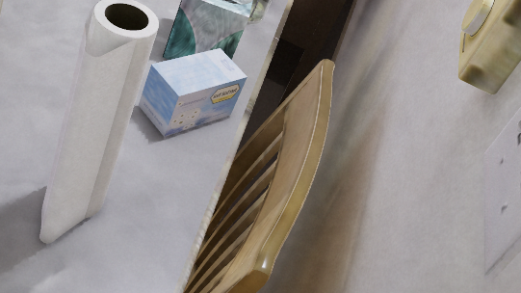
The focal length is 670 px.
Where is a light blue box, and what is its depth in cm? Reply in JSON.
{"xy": [193, 103], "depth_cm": 93.4}
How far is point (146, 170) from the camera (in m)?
0.89
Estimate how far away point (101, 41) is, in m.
0.64
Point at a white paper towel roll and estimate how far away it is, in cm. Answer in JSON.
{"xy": [119, 48], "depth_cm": 61.8}
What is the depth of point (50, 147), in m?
0.85
